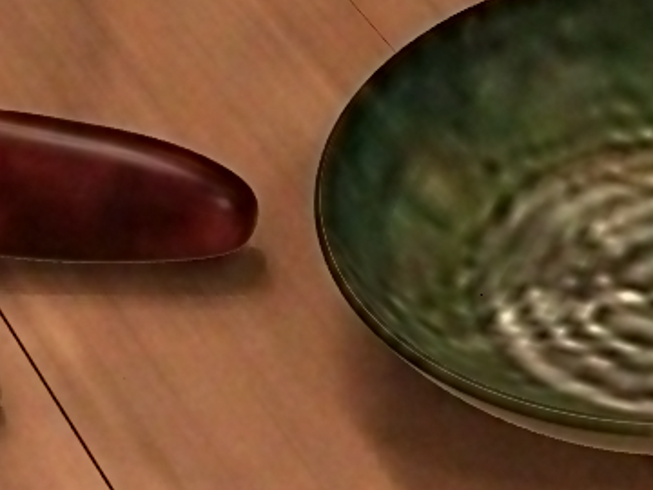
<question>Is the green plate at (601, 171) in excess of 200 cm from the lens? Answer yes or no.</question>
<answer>no</answer>
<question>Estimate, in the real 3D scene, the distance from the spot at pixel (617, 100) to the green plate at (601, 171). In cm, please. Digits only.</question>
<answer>2.6</answer>
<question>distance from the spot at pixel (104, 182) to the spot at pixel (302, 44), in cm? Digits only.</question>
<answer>12.4</answer>
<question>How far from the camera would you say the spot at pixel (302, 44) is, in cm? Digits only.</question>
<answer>102.3</answer>
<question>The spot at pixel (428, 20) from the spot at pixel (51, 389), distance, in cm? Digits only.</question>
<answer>20.3</answer>
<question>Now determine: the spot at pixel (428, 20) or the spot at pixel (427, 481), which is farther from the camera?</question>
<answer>spot at pixel (428, 20)</answer>
